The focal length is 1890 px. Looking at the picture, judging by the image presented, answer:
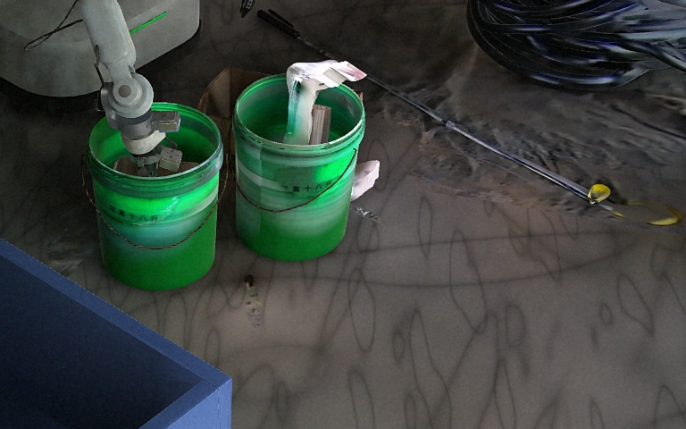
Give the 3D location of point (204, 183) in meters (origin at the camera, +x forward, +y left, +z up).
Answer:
(4.084, 0.300, 0.066)

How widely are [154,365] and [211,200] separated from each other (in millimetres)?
1362

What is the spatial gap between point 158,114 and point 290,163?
12.93 inches

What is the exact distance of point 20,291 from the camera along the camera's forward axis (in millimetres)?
2968

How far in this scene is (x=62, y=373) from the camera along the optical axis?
300.2cm

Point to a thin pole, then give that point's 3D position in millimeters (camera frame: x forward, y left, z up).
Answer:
[598, 191], at (4564, -615, 55)

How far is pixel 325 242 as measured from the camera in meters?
4.34

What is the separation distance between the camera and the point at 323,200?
4.25 meters

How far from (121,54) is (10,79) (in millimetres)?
844

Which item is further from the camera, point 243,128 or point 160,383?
point 243,128

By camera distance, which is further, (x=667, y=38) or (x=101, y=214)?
(x=667, y=38)

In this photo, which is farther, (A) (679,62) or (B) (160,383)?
(A) (679,62)

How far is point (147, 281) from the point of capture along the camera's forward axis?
13.817ft

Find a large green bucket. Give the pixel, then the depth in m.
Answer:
[180,245], 4.160 m

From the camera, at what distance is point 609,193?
14.879ft

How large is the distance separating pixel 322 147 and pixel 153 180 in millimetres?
386

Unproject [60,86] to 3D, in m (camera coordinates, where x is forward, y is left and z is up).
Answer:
(4.629, 0.691, 0.313)

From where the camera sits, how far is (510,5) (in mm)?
4953

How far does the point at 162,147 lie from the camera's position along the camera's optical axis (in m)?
4.06
